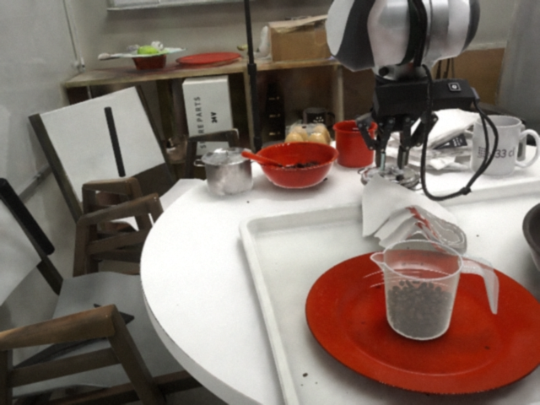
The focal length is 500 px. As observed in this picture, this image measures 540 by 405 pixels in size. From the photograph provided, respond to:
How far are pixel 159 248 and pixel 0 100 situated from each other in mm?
943

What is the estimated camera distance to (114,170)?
1.767 m

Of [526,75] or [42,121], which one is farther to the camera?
[526,75]

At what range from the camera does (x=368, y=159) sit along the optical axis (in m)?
1.042

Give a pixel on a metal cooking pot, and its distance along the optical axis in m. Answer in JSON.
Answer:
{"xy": [235, 185], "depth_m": 0.944}

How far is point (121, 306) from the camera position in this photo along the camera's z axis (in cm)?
123.0

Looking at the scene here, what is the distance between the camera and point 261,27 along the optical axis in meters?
2.129

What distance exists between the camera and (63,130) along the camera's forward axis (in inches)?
64.28

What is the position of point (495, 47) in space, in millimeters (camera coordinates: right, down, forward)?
(988, -678, 2203)

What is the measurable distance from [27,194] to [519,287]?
138.7 cm

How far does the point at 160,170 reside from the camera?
2.370 m

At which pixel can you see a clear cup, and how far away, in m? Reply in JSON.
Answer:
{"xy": [410, 292], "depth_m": 0.512}

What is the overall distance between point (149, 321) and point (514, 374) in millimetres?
900

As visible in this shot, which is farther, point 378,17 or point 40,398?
point 40,398

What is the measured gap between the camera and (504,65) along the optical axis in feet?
5.582

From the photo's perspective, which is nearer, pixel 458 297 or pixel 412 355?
pixel 412 355

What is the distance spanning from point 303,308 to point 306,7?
69.58 inches

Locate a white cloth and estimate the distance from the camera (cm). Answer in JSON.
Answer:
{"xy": [387, 202], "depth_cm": 75.0}

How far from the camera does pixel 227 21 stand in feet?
6.938

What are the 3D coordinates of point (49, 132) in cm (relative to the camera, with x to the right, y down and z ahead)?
(-69.6, -21.9, 158.6)
